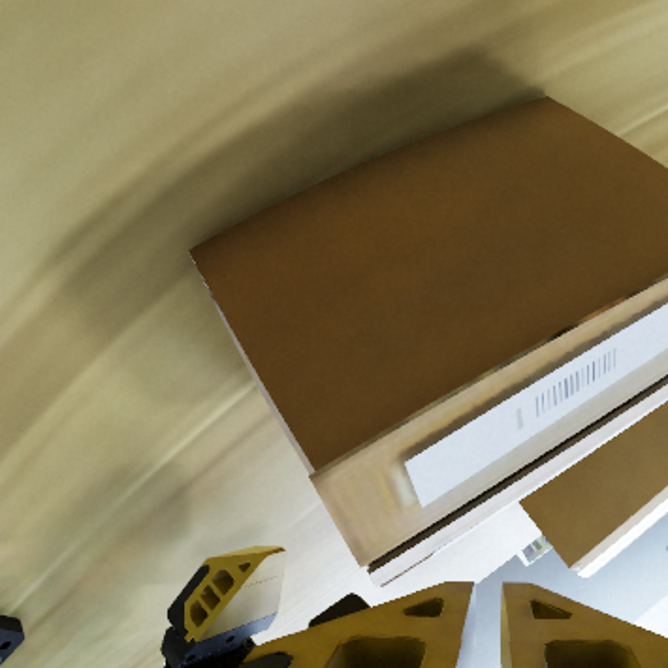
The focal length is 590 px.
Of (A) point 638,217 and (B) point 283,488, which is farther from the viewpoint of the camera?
(B) point 283,488

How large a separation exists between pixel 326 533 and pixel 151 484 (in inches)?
6.79

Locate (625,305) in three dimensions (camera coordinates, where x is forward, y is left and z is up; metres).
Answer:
(0.159, -0.085, 0.011)

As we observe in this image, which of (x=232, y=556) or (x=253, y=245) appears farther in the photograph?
(x=232, y=556)

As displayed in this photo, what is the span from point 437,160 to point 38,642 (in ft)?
1.221

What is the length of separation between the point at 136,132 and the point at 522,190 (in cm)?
13.6

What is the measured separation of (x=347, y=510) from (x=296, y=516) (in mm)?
247

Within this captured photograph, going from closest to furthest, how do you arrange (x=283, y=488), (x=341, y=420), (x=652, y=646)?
1. (x=652, y=646)
2. (x=341, y=420)
3. (x=283, y=488)

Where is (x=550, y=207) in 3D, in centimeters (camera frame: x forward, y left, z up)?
(19.6, -7.4, 4.7)

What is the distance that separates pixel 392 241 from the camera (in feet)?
0.657

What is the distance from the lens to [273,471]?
1.128 ft

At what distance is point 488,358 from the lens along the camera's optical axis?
15.9cm

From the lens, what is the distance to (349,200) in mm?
222

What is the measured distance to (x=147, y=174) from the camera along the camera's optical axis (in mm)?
199

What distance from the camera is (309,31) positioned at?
0.191 m

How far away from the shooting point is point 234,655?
28.4cm

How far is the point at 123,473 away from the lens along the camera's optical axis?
282 millimetres
